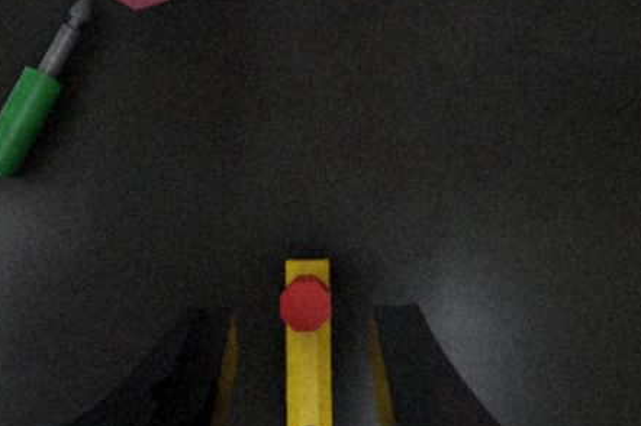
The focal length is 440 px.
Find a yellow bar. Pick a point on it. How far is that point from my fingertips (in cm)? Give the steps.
Where the fingertips would meet: at (304, 331), depth ≈ 13.1 cm
Yellow bar: at (309, 338), depth ≈ 16.4 cm
Ahead = object depth − fingertip depth = 16.4 − 13.1 = 3.3 cm
Right of the fingertips ≈ 0.1 cm
Down from the fingertips ≈ 1.2 cm
Total distance = √(ahead² + right² + down²) = √(3.3² + 0.1² + 1.2²) = 3.5 cm
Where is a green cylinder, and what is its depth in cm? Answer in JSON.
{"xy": [31, 113], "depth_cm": 17.8}
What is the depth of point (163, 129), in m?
0.190
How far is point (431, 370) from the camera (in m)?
0.104
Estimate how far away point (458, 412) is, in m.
0.093
